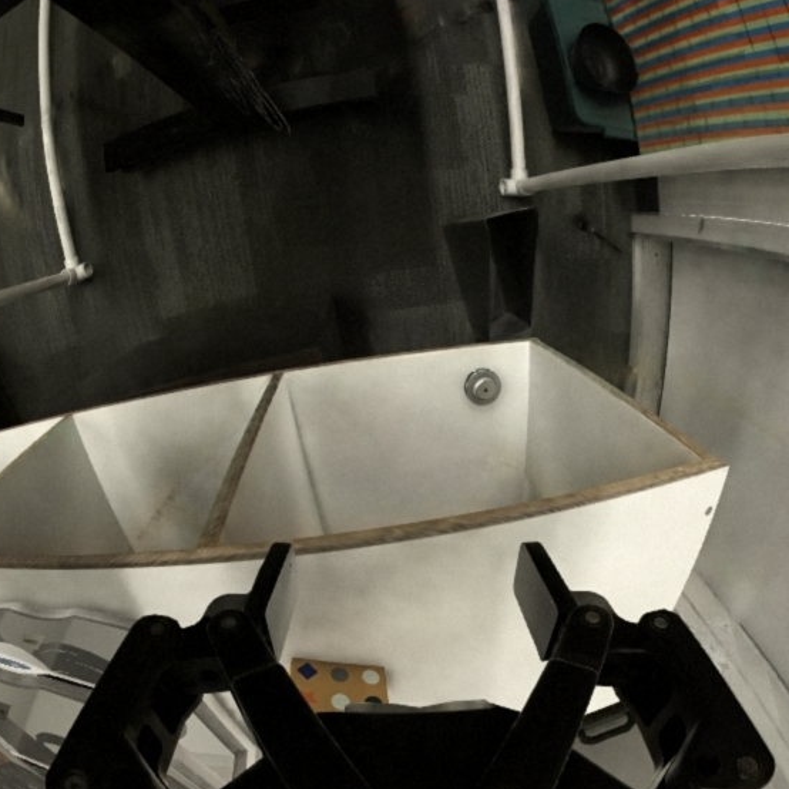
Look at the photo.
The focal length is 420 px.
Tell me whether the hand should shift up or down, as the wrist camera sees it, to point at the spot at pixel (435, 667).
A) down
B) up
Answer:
A) down
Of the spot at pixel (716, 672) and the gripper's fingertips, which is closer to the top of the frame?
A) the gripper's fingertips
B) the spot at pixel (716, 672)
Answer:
A) the gripper's fingertips
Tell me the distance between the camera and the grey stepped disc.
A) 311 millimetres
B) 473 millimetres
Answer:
B) 473 millimetres
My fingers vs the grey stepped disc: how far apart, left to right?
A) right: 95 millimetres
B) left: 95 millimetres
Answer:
A) right: 95 millimetres
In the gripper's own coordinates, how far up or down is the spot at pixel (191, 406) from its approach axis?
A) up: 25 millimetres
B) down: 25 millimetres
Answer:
B) down: 25 millimetres
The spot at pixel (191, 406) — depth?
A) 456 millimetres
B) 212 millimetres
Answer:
A) 456 millimetres
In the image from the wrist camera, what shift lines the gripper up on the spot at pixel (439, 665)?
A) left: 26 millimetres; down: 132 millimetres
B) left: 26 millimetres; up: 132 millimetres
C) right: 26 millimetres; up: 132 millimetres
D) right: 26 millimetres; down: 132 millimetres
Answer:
D) right: 26 millimetres; down: 132 millimetres
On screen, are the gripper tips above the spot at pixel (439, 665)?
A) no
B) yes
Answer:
B) yes
